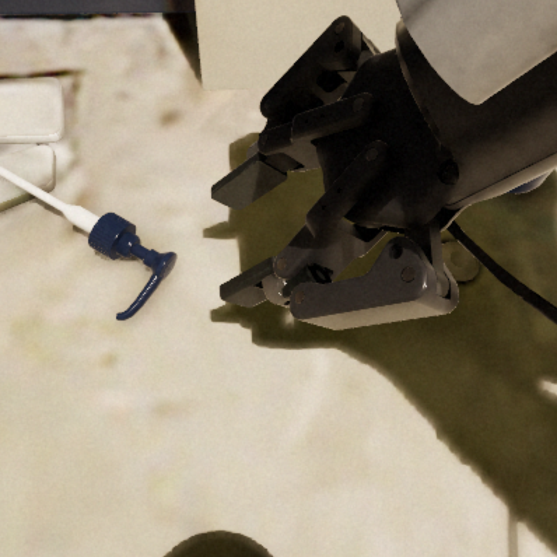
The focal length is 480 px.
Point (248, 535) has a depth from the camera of 251 mm.
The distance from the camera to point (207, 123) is 373 mm.
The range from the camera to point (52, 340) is 289 mm.
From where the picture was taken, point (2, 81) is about 360 mm away.
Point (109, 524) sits 250 mm from the camera.
